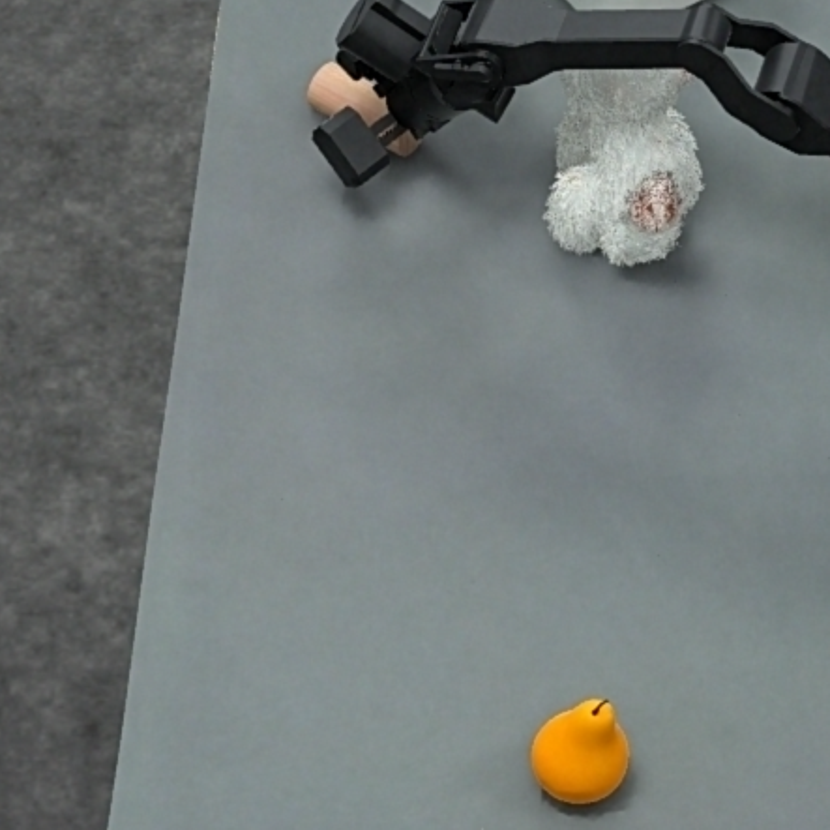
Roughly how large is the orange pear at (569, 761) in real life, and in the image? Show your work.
Real span ≈ 7.5 cm
Edges: (537, 778), (623, 735)
Apparent span = √((623 - 537)² + (778 - 735)²) = 96 px
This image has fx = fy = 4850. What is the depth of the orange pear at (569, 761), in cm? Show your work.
Distance from the camera = focal length × real span / apparent span = 4850 × 7.5 / 96 = 378.9 cm
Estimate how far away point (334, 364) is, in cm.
410.7
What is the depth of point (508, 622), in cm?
391.9
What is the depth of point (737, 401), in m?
4.083
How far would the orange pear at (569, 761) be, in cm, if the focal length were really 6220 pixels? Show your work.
Distance from the camera = focal length × real span / apparent span = 6220 × 7.5 / 96 = 485.9 cm
